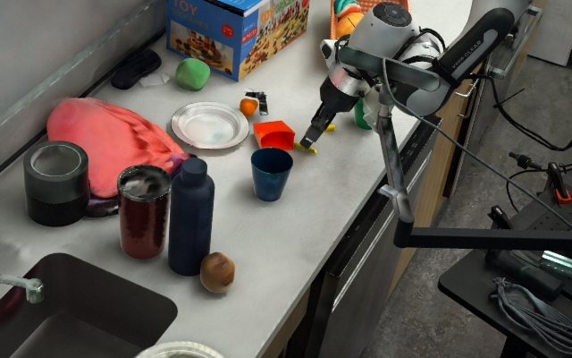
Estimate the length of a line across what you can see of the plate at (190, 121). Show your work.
Physical span ≈ 15.6 cm
Edges: (170, 125), (248, 125)
Span in pixels = 248 − 170 = 78 px
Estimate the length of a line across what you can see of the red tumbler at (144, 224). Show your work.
Physical span ≈ 8.2 cm
Edges: (118, 223), (167, 225)
Span in pixels = √((167 − 118)² + (225 − 223)²) = 49 px
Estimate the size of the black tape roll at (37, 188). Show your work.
Physical span ≈ 10.9 cm
Edges: (24, 171), (88, 171)
Span in pixels = 88 − 24 = 64 px
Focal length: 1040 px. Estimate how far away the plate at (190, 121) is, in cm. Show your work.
Distance from the camera = focal length × physical span / span in pixels = 1040 × 15.6 / 78 = 208.0 cm
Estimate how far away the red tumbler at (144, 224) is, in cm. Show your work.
Distance from the camera = focal length × physical span / span in pixels = 1040 × 8.2 / 49 = 174.0 cm
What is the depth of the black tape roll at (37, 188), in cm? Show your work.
Distance from the camera = focal length × physical span / span in pixels = 1040 × 10.9 / 64 = 177.1 cm
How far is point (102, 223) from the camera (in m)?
1.86
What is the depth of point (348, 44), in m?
1.90
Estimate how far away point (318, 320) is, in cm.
199.8
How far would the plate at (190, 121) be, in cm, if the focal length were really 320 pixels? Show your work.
Distance from the camera = focal length × physical span / span in pixels = 320 × 15.6 / 78 = 64.0 cm
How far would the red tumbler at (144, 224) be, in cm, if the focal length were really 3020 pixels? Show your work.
Distance from the camera = focal length × physical span / span in pixels = 3020 × 8.2 / 49 = 505.4 cm
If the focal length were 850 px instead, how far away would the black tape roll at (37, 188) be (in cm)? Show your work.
Distance from the camera = focal length × physical span / span in pixels = 850 × 10.9 / 64 = 144.8 cm
